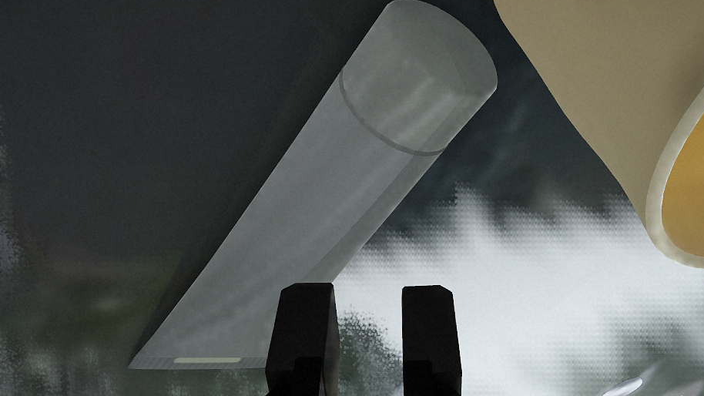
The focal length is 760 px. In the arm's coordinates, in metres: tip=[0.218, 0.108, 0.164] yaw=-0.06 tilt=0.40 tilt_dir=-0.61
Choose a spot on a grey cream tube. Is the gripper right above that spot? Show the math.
Grey cream tube: pixel (292, 234)
Going straight down, the gripper lands at: (262, 30)
Offset right in the picture ≈ -0.004 m
Offset up in the picture ≈ -0.050 m
Picture right, in the arm's axes = (cos(yaw), sin(yaw)) = (cos(-0.06), sin(-0.06)) = (0.998, -0.060)
Picture up, in the arm's axes = (-sin(yaw), cos(yaw)) = (0.060, 0.998)
Move = offset right × picture right + offset up × picture up = -0.004 × (0.998, -0.060) + (-0.050) × (0.060, 0.998) = (-0.007, -0.050) m
Goal = tip + move = (0.218, 0.108) + (-0.007, -0.050) = (0.211, 0.058) m
Length of the move = √((-0.007)² + (-0.050)²) = 0.050 m
Lined up (within 0.02 m)? 0.050 ≥ 0.02, so no
